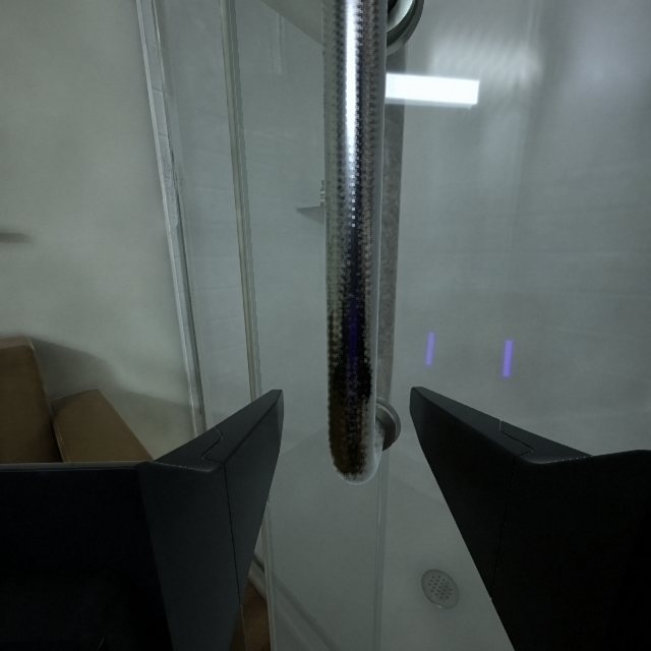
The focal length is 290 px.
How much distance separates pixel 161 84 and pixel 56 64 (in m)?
0.226

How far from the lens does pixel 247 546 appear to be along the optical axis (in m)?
0.069

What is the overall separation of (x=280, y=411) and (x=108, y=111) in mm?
1035

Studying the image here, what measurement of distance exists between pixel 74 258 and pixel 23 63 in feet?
1.367

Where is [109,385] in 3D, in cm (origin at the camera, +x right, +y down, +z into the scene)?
(-62.8, 17.3, 85.4)

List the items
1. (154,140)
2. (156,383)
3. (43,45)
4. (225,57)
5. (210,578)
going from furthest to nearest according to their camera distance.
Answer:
(156,383) → (154,140) → (43,45) → (225,57) → (210,578)

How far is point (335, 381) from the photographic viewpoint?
104 millimetres

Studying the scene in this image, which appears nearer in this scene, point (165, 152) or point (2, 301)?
point (2, 301)

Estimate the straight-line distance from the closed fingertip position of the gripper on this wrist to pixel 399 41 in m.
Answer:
0.156

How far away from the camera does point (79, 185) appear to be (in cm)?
74.0

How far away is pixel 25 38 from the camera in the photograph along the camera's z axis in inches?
25.13

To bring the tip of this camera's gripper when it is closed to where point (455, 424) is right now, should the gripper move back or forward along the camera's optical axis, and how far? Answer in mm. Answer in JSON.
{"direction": "back", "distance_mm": 32}

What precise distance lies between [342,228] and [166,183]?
985mm

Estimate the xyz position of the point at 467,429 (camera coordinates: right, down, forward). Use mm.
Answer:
(35, 25, 72)

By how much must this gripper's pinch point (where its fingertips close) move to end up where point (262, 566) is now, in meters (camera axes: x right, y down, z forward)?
(-0.211, 0.752, 0.844)

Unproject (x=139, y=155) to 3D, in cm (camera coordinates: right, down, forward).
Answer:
(-52.0, -47.7, 82.3)

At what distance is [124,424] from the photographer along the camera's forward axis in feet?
1.985

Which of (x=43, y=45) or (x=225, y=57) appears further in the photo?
(x=43, y=45)

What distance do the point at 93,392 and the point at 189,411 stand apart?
344 mm

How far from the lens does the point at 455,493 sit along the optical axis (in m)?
0.078

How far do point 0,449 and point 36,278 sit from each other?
387mm

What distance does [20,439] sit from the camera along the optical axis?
58.3 centimetres

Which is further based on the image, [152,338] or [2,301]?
[152,338]

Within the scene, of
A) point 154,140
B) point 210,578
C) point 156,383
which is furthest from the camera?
point 156,383

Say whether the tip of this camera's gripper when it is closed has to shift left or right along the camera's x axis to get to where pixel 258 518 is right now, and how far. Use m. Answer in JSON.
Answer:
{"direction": "left", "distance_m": 0.025}

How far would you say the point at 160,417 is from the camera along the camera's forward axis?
0.976 meters

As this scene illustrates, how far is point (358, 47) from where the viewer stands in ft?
0.258
